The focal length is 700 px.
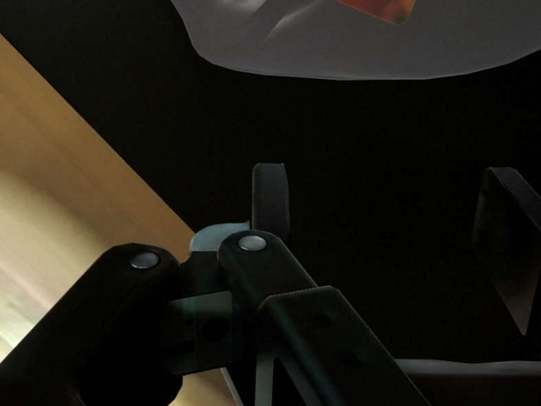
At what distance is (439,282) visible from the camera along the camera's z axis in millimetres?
269

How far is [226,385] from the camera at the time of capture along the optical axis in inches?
45.94

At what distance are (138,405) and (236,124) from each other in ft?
0.448

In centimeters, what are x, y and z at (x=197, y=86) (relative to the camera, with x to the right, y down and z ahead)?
(-2.4, -3.9, 23.3)

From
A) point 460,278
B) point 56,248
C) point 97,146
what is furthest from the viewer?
point 56,248

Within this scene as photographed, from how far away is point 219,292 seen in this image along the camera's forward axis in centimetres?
11.6

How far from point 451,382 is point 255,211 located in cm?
5.7

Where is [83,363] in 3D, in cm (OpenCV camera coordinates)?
(-2.5, 2.1, 9.2)

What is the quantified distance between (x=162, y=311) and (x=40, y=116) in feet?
2.970

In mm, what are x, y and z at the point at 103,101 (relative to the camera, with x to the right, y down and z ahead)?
(-56, -34, 234)

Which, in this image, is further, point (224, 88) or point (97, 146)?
point (97, 146)

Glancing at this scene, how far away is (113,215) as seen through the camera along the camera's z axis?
1025 millimetres

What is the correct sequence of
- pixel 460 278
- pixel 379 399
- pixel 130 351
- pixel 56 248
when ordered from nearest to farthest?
pixel 379 399, pixel 130 351, pixel 460 278, pixel 56 248

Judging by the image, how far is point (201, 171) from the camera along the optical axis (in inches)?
9.67

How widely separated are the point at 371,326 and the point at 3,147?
822 millimetres

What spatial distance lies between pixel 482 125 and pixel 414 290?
68 mm

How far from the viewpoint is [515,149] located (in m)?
0.247

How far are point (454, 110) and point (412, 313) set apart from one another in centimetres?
8.2

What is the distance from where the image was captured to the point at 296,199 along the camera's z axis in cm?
25.2

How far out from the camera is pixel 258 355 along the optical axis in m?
0.106

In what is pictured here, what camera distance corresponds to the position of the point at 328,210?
25.4 centimetres

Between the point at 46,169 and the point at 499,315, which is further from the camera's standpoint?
the point at 46,169

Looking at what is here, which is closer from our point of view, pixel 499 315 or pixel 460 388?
pixel 460 388
